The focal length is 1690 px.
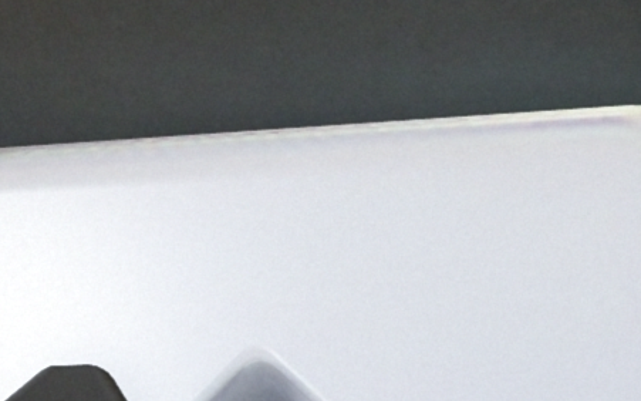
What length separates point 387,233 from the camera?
129 mm

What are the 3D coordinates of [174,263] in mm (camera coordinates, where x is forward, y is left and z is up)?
(132, 11, -5)

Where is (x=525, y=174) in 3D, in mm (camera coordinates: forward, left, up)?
(129, -15, 2)

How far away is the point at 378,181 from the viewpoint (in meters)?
0.131

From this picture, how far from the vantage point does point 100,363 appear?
0.131 meters

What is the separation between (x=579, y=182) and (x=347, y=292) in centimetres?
1.9

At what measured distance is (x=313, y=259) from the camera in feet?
0.426

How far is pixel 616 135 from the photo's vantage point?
12.8cm

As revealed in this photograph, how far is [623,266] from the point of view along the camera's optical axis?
0.126 m

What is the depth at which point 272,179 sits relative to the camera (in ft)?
0.433

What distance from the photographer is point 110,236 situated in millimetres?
133

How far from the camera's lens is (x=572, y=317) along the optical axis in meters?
0.125

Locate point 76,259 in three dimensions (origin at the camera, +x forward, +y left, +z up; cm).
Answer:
(13.3, 1.9, -0.5)
